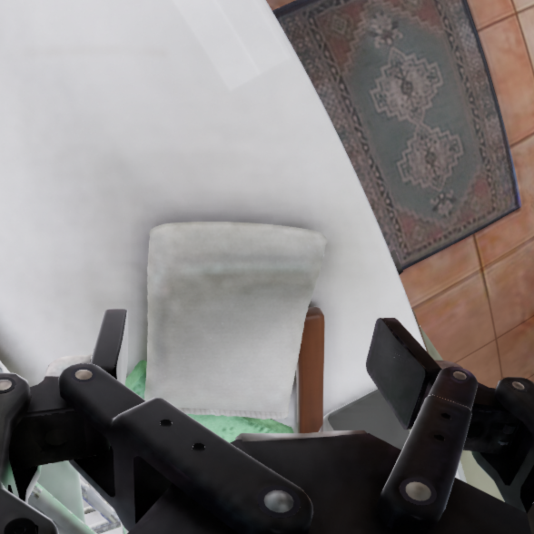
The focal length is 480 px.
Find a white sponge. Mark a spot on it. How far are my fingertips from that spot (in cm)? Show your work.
Where the fingertips would meet: at (246, 320), depth ≈ 17.2 cm
White sponge: at (213, 275), depth ≈ 19.7 cm
Ahead = object depth − fingertip depth = 19.7 − 17.2 = 2.5 cm
Right of the fingertips ≈ -1.1 cm
Down from the fingertips ≈ -1.7 cm
Straight-line distance = √(ahead² + right² + down²) = √(2.5² + (-1.1)² + (-1.7)²) = 3.2 cm
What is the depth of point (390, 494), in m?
0.075
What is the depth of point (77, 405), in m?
0.103
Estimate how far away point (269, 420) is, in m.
0.278
